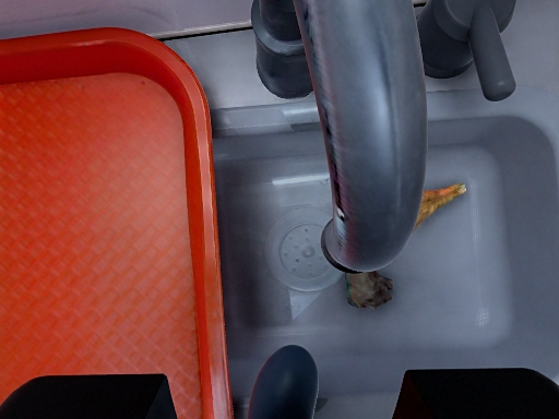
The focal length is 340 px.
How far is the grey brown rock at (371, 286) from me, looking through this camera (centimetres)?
Roughly 22.4 cm
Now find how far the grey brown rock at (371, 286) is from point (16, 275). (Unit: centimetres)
Roughly 21.2 cm
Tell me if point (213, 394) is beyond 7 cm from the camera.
Yep
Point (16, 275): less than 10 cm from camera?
Nope
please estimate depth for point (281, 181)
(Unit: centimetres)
Roughly 25.8 cm
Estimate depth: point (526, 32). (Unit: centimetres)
Roughly 19.5 cm
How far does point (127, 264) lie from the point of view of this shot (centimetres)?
Roughly 19.3 cm
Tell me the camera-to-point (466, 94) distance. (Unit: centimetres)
Roughly 19.1 cm
